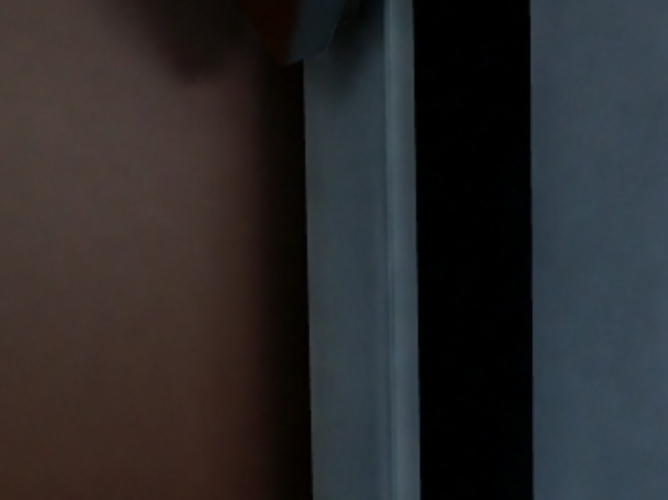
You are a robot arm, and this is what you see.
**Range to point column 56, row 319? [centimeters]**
11.8 centimeters

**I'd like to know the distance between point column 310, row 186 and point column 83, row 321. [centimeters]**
2.1 centimeters

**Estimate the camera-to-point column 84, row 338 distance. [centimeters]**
11.9 centimeters

